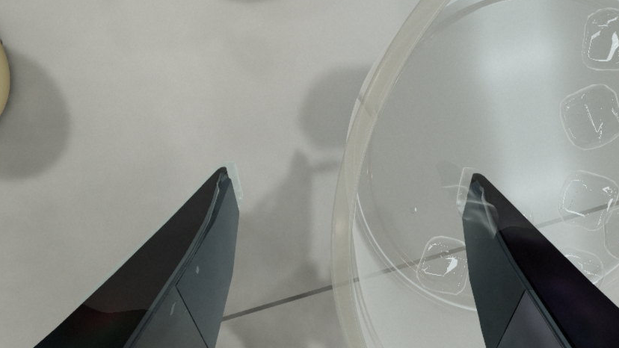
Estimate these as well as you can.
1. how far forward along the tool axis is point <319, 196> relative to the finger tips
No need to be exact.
Looks like 4 cm.
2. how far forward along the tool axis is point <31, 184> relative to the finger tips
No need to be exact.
Looks like 4 cm.
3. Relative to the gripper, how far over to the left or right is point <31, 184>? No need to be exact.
It's 11 cm left.
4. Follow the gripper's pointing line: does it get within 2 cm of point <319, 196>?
No.
